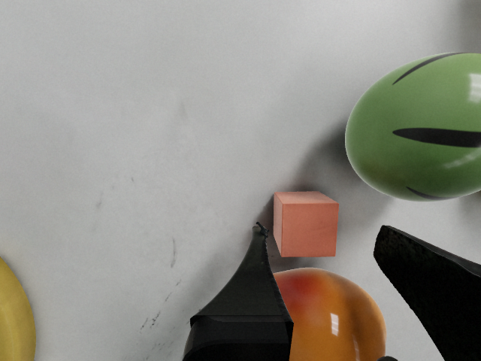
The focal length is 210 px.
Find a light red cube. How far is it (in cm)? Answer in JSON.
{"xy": [305, 222], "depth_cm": 12.7}
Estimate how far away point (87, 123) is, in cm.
15.1
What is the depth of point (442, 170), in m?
0.09
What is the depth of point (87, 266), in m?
0.17
